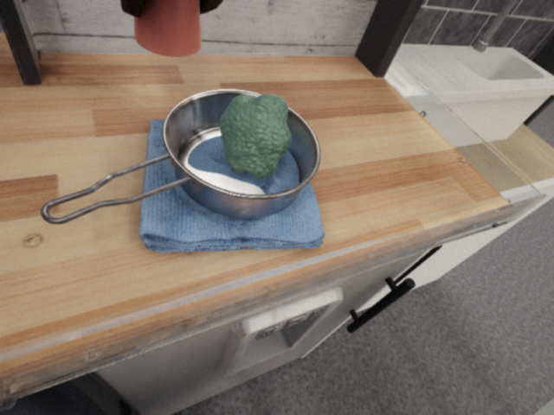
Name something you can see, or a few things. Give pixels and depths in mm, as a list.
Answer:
- silver metal pan [197, 184]: 168 mm
- green broccoli [253, 145]: 180 mm

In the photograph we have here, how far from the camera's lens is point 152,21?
0.185 m

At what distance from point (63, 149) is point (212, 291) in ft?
0.447

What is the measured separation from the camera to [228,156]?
0.197m

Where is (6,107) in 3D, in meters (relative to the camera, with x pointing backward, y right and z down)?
(-0.212, -0.183, -0.067)

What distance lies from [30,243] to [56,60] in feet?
0.573

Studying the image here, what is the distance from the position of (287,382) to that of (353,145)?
61.3 cm

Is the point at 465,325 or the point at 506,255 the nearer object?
the point at 465,325

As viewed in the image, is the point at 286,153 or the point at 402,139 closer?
the point at 286,153

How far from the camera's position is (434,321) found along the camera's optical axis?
0.874m

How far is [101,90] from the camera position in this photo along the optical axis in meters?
0.244

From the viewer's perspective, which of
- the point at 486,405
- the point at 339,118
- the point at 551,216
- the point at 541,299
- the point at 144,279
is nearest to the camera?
the point at 144,279

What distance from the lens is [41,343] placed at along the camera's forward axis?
0.443ft

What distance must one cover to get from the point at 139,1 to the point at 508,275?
1.261 metres

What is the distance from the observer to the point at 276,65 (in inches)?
13.04

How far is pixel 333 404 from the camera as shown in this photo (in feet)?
2.264

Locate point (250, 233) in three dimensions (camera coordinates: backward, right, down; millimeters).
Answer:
(-183, -15, 15)

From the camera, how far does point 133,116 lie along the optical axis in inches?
9.24
